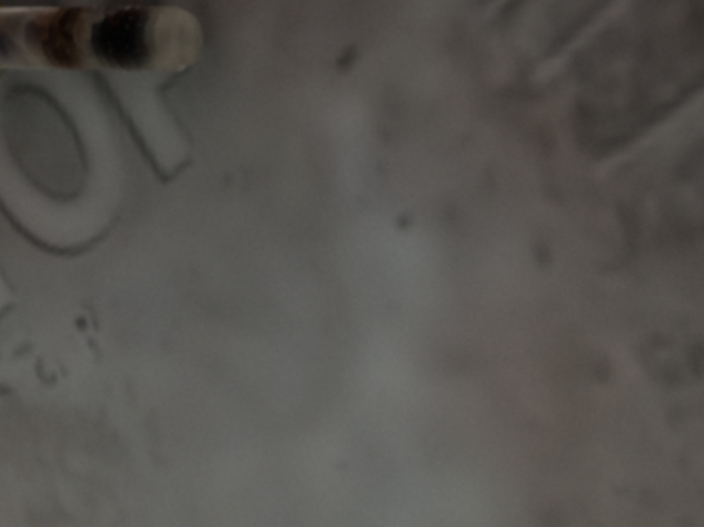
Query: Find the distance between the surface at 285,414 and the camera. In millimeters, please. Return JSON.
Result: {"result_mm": 148}
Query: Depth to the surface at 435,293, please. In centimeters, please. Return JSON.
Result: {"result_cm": 13.0}
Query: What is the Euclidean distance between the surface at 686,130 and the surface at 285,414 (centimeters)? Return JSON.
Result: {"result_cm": 7.0}
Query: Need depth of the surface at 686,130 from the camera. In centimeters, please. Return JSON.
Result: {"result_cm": 10.8}
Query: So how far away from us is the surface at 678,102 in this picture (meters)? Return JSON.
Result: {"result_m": 0.108}
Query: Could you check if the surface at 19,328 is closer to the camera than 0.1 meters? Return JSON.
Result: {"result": false}
